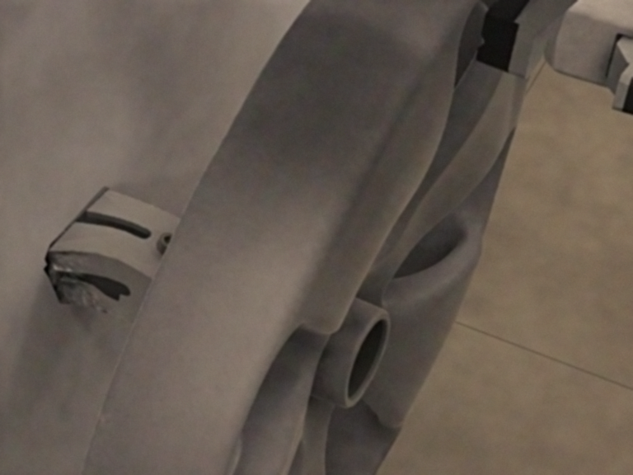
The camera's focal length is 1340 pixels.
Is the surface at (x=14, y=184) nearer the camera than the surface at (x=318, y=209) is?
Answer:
no
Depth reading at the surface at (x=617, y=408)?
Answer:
about 1.69 m
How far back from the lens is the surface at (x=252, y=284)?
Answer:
about 0.33 m
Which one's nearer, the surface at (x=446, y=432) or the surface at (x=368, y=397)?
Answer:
the surface at (x=368, y=397)
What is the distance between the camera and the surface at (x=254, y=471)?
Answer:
about 0.38 m
